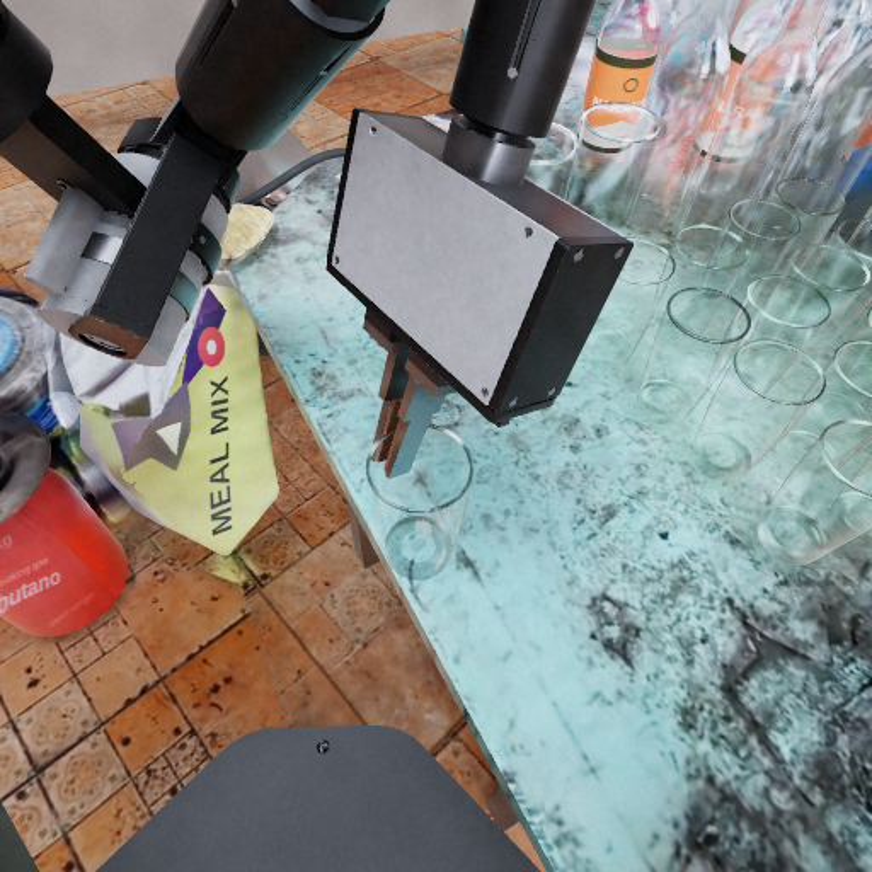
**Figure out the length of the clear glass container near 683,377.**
~0.115 meters.

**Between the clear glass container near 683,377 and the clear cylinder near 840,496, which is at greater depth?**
The clear glass container.

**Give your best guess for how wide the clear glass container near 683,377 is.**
~0.057 meters.

